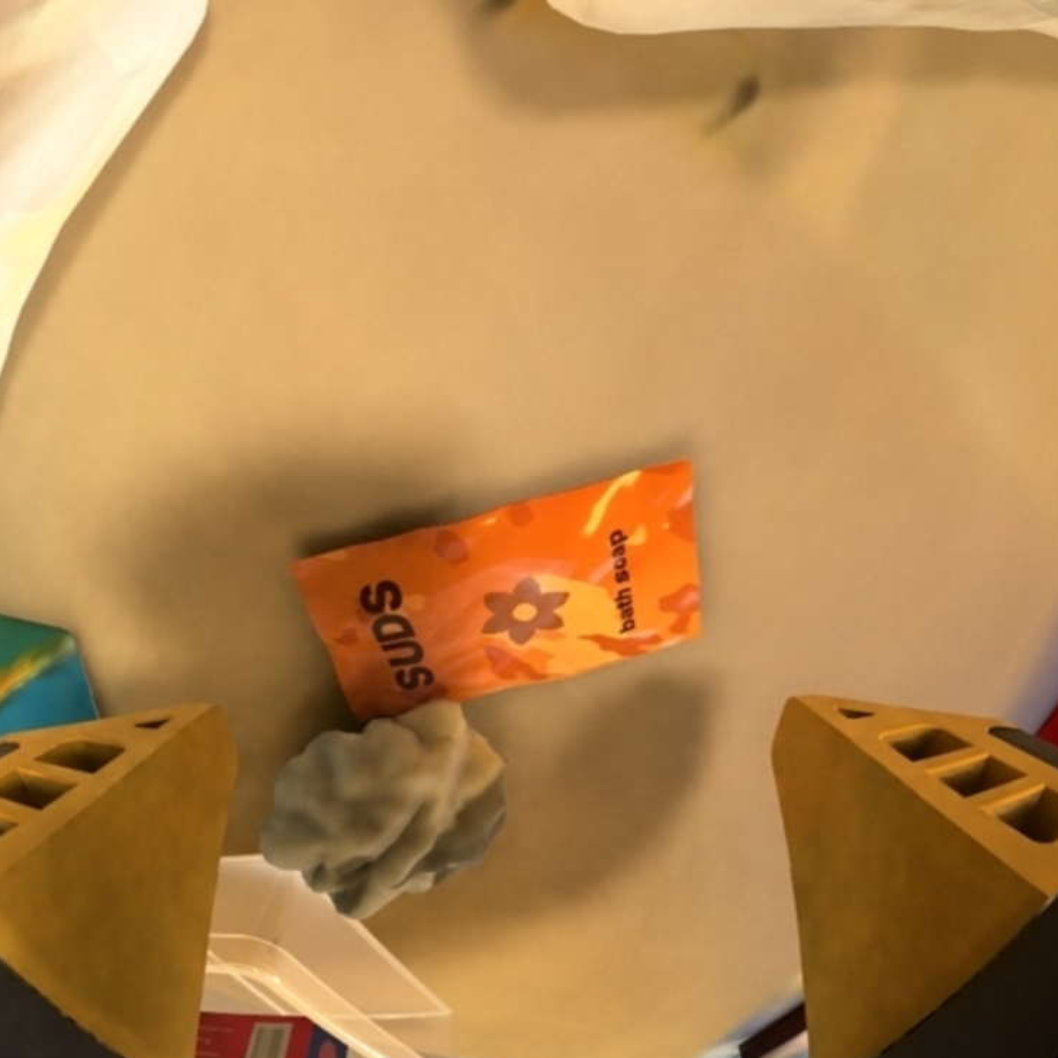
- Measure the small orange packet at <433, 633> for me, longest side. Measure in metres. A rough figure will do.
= 0.08
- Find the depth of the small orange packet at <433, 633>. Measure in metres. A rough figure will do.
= 0.12
